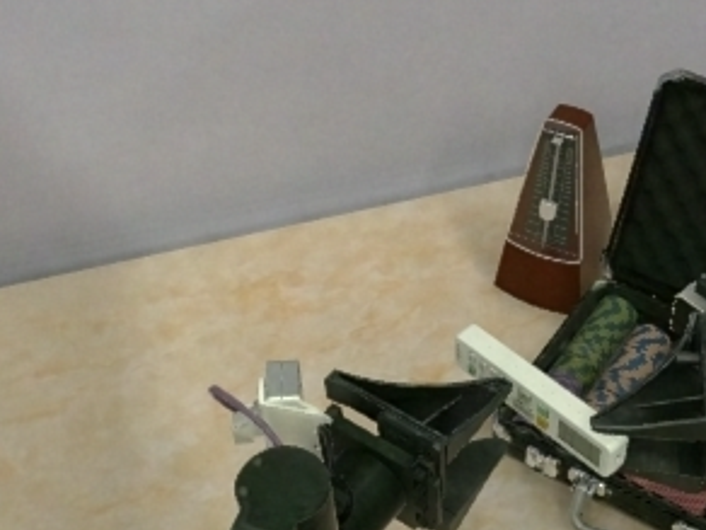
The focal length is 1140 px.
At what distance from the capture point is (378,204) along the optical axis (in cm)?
131.9

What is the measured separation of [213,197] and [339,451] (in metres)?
0.533

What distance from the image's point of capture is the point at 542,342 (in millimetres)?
1113

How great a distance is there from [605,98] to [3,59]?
0.642 metres

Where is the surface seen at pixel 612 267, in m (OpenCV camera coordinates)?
(0.255, 0.003, 1.121)

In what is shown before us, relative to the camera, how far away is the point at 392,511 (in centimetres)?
75.1

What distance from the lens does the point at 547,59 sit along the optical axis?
48.29 inches

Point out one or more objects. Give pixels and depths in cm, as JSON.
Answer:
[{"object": "white remote control", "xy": [533, 386], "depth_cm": 80.4}, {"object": "metronome", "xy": [525, 279], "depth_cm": 113.0}]

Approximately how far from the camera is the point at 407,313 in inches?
45.36

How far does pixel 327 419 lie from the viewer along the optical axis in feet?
2.528

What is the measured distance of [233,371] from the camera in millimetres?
1115

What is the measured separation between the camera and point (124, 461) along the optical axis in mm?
1050

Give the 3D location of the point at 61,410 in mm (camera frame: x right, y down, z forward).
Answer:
(-281, 141, 1097)
